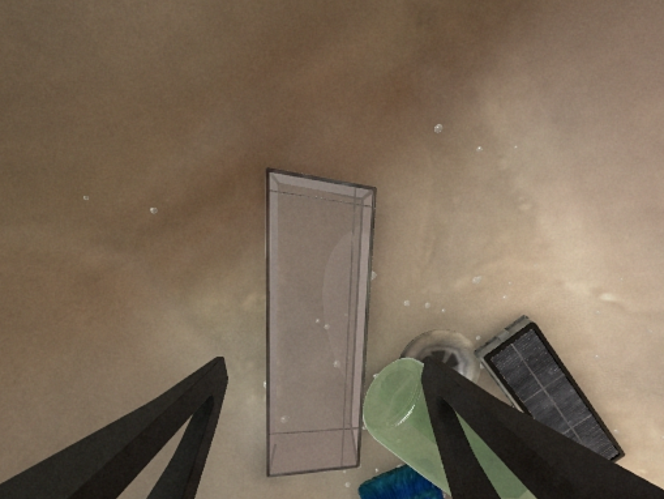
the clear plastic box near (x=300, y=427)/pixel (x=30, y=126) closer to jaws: The clear plastic box near (x=300, y=427).
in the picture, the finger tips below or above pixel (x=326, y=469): Above.
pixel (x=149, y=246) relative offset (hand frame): Left: 0.12 metres, up: 0.02 metres and forward: 0.08 metres.
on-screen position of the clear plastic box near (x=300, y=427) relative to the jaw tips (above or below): Below.
